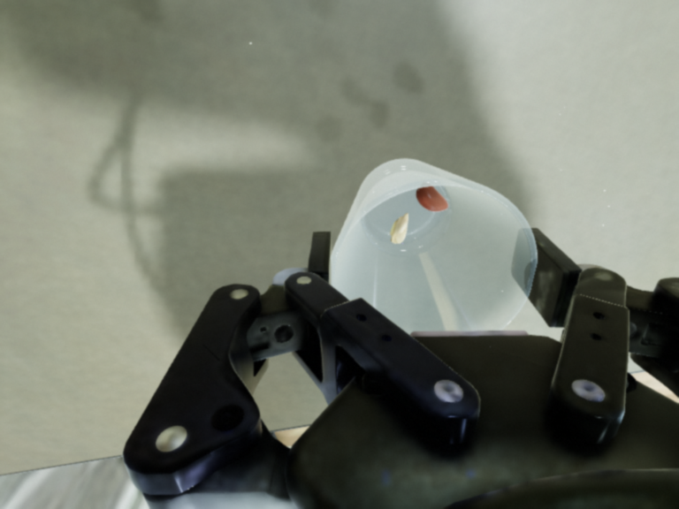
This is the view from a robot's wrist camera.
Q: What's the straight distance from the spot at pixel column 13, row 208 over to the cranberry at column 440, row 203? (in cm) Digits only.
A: 25.5
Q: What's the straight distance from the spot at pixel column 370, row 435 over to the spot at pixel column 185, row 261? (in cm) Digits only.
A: 21.8
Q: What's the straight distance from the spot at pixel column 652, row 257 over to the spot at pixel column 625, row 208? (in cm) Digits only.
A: 4.5
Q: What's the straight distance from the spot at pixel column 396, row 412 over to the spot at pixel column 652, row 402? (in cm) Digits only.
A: 5.0
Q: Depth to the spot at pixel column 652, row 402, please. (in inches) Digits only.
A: 3.0
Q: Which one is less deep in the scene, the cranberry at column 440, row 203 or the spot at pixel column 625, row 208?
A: cranberry at column 440, row 203
